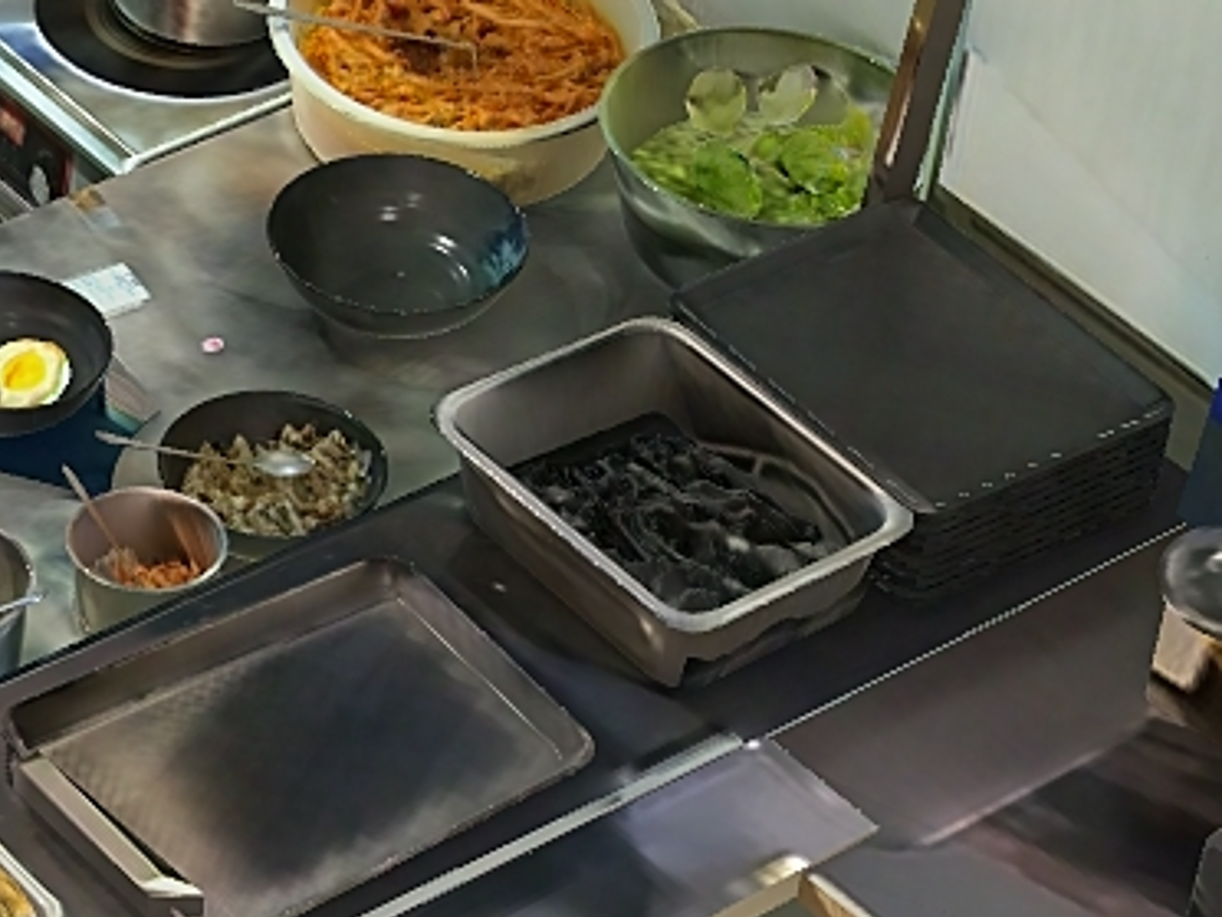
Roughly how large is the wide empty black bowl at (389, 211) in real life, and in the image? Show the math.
Actual span ≈ 23.3 cm
Opposite edges: (269, 244), (528, 244)
Apparent span = 528 − 269 = 259 px
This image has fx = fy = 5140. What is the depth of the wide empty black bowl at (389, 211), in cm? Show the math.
Distance = focal length × actual span ÷ apparent span = 5140 × 23.3 ÷ 259 = 462.4 cm
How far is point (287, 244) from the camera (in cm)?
464.8
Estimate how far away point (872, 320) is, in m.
4.357
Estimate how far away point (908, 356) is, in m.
4.322
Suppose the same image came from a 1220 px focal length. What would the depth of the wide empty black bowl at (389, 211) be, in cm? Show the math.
Distance = focal length × actual span ÷ apparent span = 1220 × 23.3 ÷ 259 = 109.8 cm
